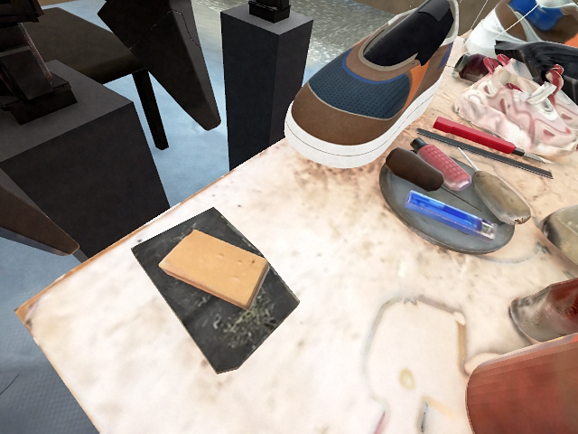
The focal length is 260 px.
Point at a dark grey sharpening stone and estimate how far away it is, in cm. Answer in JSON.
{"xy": [235, 344], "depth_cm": 15.9}
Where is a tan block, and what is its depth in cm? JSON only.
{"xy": [206, 270], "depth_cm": 17.1}
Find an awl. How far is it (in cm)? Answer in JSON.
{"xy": [517, 208], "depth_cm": 23.8}
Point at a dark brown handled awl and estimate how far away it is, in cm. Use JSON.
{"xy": [405, 158], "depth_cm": 25.5}
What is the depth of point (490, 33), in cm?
52.3
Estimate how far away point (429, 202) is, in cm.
24.6
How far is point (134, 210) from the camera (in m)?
0.40
